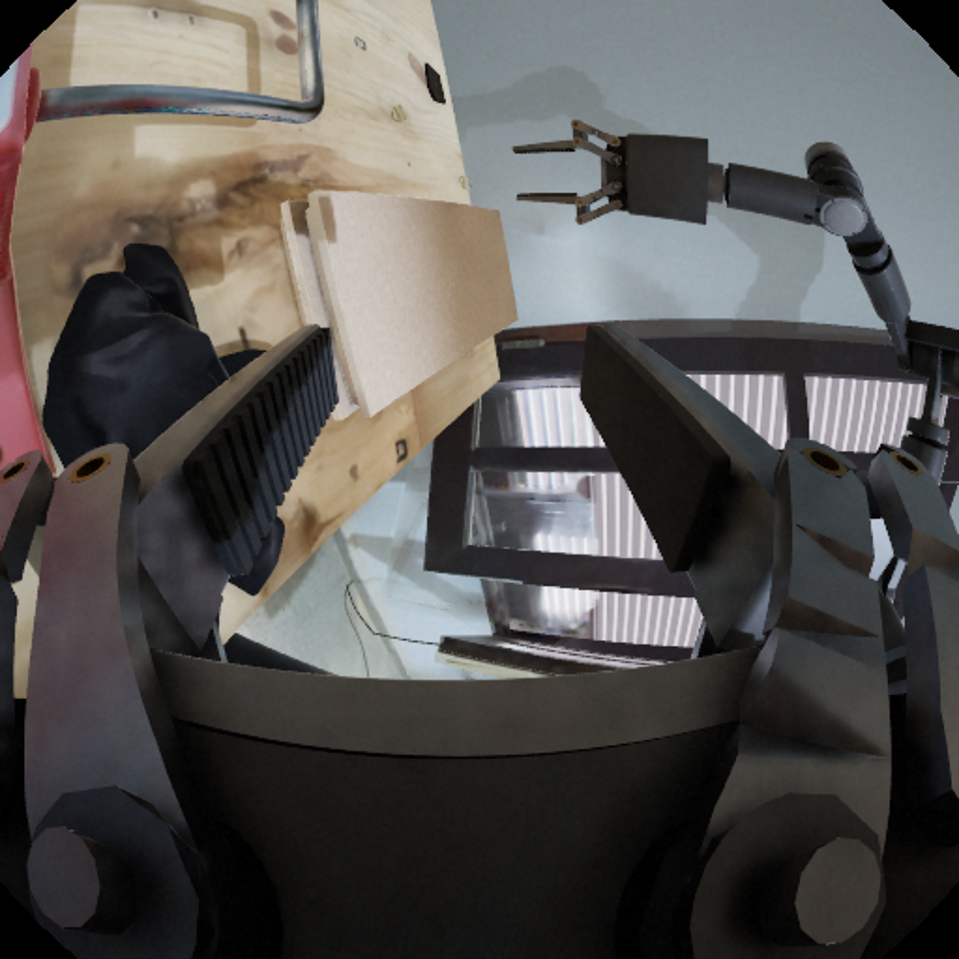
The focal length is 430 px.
[INFO] left/right shift for the spot at (341, 199): Left by 2.5 inches
[INFO] the spot at (620, 206) left/right from fingers: Right by 6.2 inches
[INFO] jaw tips to the spot at (620, 206) forward along the tool axis: 13.1 inches
